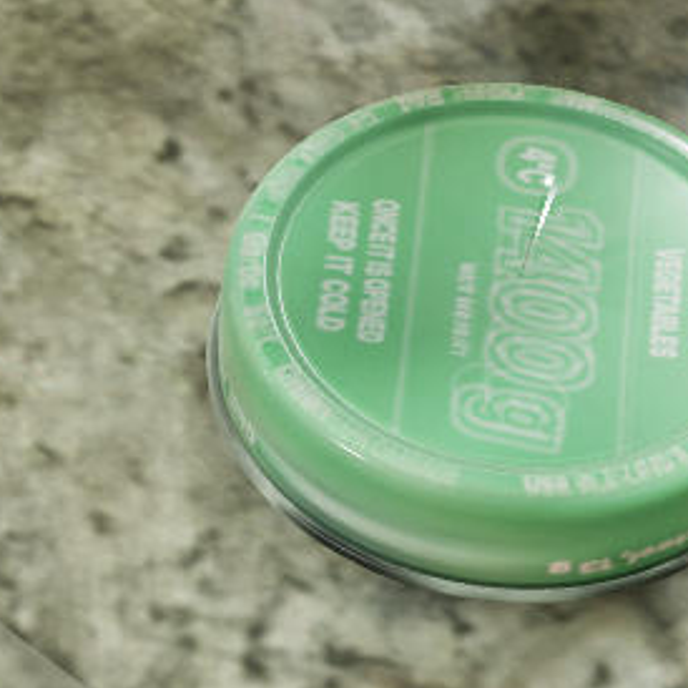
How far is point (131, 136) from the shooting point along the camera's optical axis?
570mm

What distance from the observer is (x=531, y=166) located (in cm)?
54.9

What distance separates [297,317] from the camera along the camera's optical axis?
0.530 m

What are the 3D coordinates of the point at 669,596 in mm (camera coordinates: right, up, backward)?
(38, -30, -525)

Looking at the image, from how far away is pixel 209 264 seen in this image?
556 mm

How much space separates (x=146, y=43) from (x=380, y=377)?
0.078 metres

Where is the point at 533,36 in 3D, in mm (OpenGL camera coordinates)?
(25, 41, -587)

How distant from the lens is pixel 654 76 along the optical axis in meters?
0.584

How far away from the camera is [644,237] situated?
54.2 centimetres

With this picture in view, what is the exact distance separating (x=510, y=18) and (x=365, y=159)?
0.050 meters

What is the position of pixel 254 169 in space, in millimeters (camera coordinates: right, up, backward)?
(-11, 22, -568)

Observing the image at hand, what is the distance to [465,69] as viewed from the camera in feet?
1.911

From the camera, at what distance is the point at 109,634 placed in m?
0.516

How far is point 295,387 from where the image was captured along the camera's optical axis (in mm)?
521
